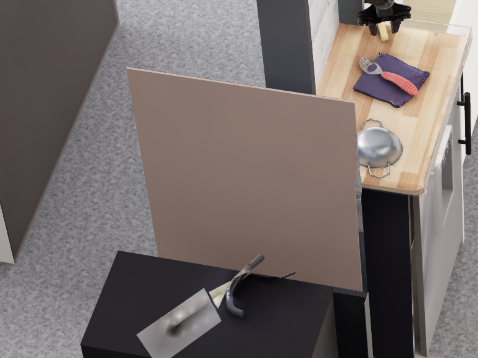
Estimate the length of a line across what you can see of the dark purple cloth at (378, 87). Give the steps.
Actual span ≈ 10.8 cm
Endpoints: (358, 78), (409, 100)
Apparent span = √((409 − 358)² + (100 − 78)²) = 56 px
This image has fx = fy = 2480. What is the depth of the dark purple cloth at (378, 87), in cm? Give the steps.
Depth = focal length × actual span ÷ apparent span = 2480 × 10.8 ÷ 56 = 478.3 cm
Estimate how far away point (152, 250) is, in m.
5.17
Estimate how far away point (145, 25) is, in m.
5.61
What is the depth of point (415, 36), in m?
4.69
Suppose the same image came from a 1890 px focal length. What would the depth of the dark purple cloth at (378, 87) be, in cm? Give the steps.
Depth = focal length × actual span ÷ apparent span = 1890 × 10.8 ÷ 56 = 364.5 cm
